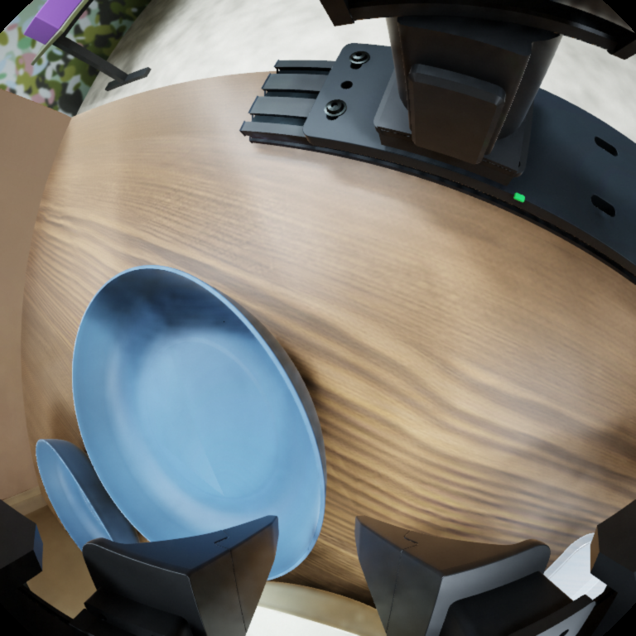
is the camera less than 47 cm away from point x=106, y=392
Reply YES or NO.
YES
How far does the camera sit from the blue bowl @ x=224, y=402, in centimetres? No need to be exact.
17 cm
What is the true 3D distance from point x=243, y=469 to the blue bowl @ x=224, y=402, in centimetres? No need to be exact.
5 cm
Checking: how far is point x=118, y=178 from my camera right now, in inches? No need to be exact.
8 in
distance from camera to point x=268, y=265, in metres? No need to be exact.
0.16 m
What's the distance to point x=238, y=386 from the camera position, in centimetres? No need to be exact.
17 cm
